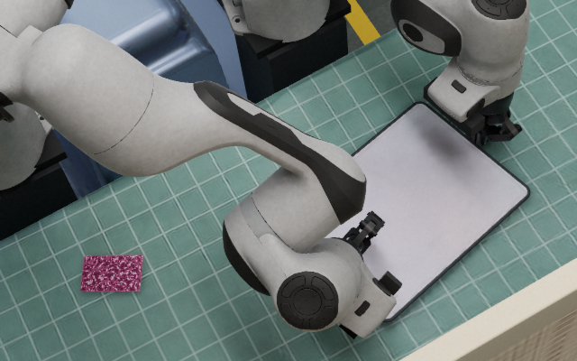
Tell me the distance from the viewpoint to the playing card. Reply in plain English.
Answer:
About 1.69 meters.
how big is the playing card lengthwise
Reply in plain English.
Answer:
Somewhere around 0.09 meters.
